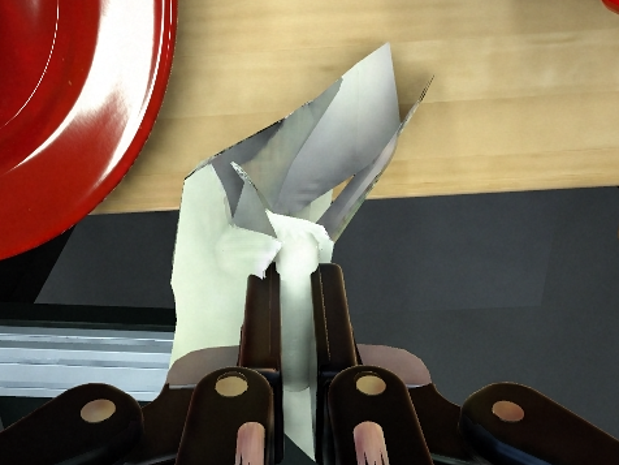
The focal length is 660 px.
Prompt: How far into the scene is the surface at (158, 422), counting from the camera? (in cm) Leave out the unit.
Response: 9.6

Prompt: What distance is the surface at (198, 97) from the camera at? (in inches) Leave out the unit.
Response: 10.9

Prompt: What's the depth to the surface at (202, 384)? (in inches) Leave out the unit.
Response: 3.8

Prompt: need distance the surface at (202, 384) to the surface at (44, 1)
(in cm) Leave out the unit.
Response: 21.1

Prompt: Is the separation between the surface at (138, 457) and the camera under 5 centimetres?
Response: No.

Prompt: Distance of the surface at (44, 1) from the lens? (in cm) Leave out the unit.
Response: 25.2

